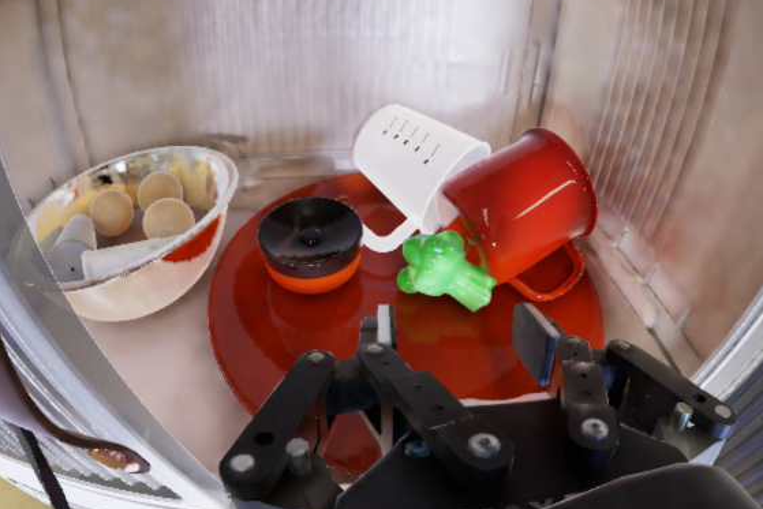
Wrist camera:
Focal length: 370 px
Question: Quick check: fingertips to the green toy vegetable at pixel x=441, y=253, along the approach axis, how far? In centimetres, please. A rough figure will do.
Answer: Still 5 centimetres.

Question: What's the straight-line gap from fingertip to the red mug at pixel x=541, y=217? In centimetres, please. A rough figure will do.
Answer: That's about 9 centimetres.

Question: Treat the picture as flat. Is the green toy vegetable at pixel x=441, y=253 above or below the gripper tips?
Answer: In the picture, the green toy vegetable at pixel x=441, y=253 is above the gripper tips.

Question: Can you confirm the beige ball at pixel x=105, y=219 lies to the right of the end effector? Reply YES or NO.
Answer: NO

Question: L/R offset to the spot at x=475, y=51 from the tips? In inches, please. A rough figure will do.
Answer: I'd say 2 inches right.

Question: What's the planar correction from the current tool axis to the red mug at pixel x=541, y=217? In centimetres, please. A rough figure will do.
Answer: Shift 6 centimetres right and 4 centimetres up.

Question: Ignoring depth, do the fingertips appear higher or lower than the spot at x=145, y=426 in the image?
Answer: In the image, the fingertips appear higher than the spot at x=145, y=426.

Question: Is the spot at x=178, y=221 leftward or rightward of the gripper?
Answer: Confirmed: left.

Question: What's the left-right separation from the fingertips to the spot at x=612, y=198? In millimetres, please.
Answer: Should be 130 millimetres right.

